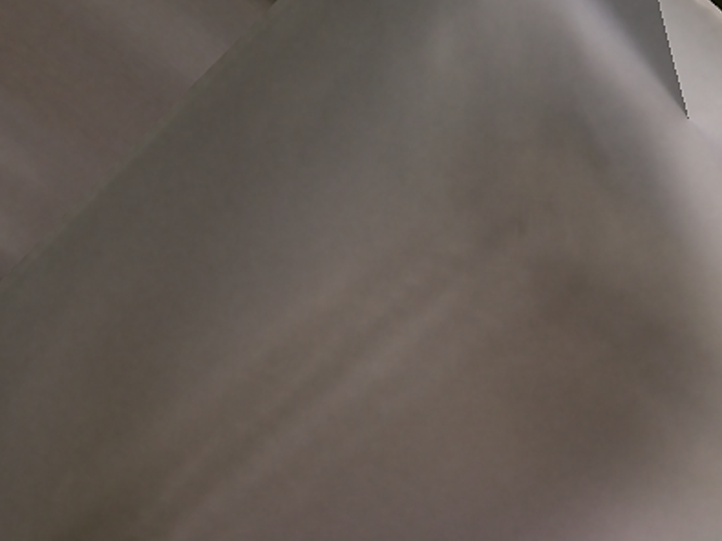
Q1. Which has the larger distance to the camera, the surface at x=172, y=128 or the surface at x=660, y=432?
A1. the surface at x=172, y=128

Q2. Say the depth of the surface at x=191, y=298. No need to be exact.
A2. about 11 inches

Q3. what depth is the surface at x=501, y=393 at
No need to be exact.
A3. about 9 inches

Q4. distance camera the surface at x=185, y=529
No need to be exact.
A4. about 10 inches

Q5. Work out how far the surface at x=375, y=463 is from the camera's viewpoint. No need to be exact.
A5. about 9 inches

